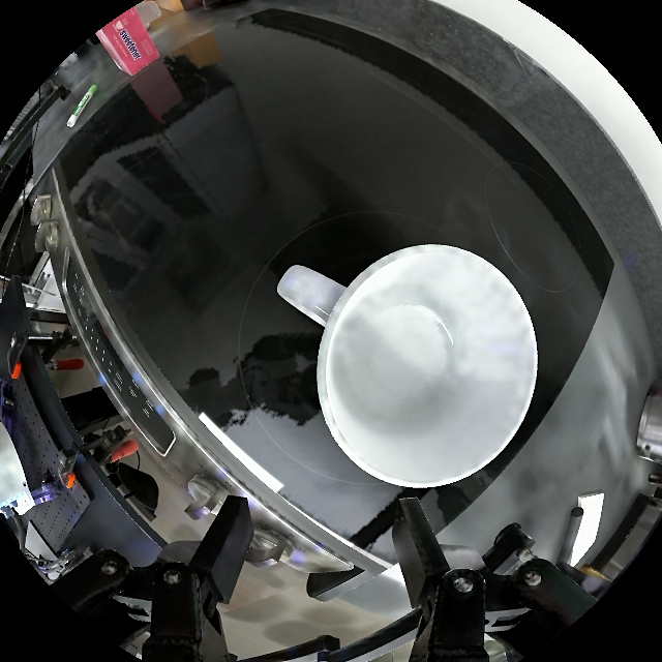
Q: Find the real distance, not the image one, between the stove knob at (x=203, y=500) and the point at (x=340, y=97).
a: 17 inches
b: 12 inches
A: a
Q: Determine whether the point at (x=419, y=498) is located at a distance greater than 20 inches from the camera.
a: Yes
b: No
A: b
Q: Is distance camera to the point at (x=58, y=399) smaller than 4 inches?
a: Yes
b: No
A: b
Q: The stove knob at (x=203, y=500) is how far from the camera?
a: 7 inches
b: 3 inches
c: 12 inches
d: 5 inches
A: a
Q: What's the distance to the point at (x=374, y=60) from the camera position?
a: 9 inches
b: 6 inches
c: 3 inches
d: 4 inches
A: a
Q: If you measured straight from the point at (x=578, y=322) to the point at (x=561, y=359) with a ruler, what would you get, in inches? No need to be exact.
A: 2 inches
